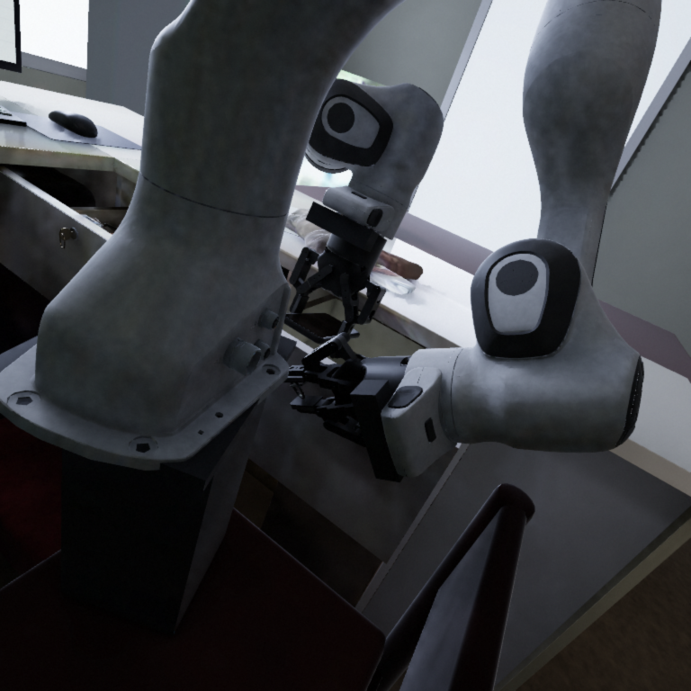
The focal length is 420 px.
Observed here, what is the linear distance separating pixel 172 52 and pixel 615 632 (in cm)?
160.4

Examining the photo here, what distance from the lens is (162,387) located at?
0.842ft

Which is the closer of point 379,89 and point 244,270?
point 244,270

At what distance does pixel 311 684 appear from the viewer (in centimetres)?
49.0

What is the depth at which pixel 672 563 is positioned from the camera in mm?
1504

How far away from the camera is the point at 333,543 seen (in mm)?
733

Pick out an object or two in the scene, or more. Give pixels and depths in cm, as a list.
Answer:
- mouse mat [43,123]: 86.1 cm
- computer mouse [73,124]: 85.3 cm

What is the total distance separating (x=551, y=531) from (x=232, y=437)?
0.591m

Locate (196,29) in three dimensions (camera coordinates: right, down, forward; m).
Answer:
(-0.081, -0.172, 0.228)

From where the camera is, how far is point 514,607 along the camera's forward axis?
2.400ft

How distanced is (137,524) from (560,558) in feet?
2.051

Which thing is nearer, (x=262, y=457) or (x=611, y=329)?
(x=611, y=329)

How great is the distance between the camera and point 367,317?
0.582m

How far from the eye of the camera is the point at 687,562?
153.6cm

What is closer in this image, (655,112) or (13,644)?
(13,644)

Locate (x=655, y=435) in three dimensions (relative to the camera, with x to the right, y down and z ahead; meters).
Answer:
(0.412, 0.119, 0.555)

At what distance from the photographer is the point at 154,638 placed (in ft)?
1.568

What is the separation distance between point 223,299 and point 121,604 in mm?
412
